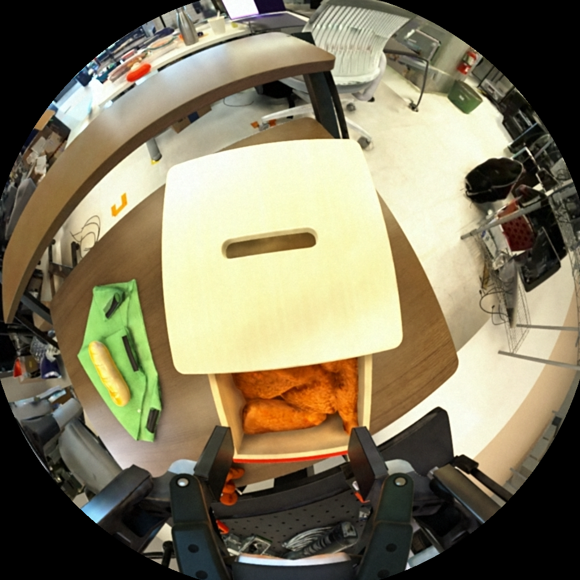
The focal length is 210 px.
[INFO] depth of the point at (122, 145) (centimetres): 11
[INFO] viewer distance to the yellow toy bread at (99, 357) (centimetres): 19
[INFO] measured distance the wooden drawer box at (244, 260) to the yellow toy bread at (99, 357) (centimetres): 27
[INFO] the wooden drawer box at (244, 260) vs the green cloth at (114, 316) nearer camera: wooden drawer box
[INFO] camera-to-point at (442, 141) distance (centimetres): 100
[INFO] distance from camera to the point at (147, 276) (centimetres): 23
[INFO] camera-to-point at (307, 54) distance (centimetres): 12
